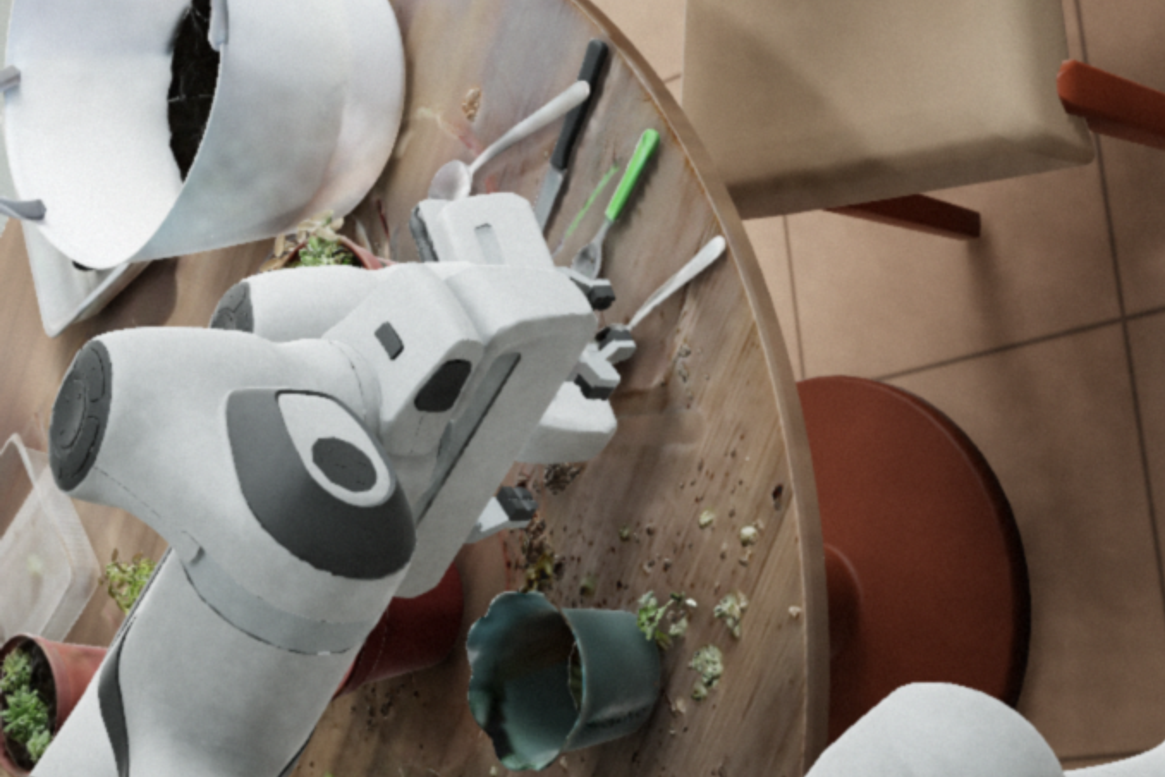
Distance, the steel spoon at pixel (456, 172) to the small steel spoon at pixel (684, 277) in feet? Leave out the unit.

1

Wider than 0.2 ft? I mean the teal pot at pixel (555, 655).

yep

